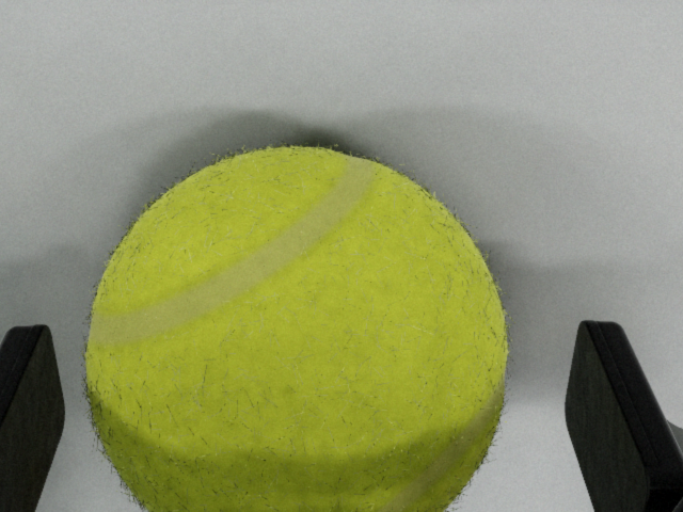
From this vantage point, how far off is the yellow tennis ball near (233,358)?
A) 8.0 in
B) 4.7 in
B)
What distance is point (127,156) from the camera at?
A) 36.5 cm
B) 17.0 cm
B)
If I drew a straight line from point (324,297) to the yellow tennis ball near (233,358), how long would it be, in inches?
0.6 in
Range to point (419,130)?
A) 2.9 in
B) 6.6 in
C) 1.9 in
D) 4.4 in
B)
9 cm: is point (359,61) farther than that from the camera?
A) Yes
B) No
A)
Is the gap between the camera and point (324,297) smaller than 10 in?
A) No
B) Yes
B)
